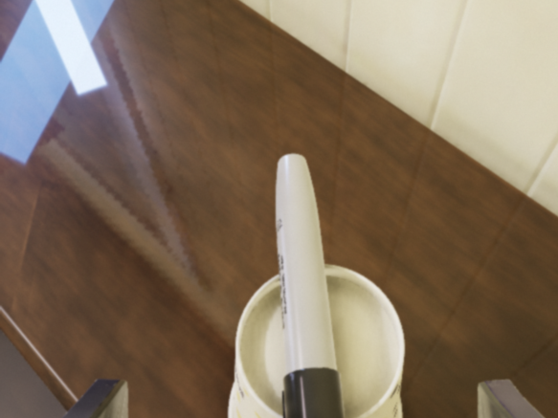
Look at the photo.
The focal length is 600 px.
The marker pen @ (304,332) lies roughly 0.03 meters from the fingertips.
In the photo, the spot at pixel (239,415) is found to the left of the gripper.
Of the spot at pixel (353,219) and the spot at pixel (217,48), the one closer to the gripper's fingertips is the spot at pixel (353,219).
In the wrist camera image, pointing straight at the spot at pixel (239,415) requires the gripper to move down.
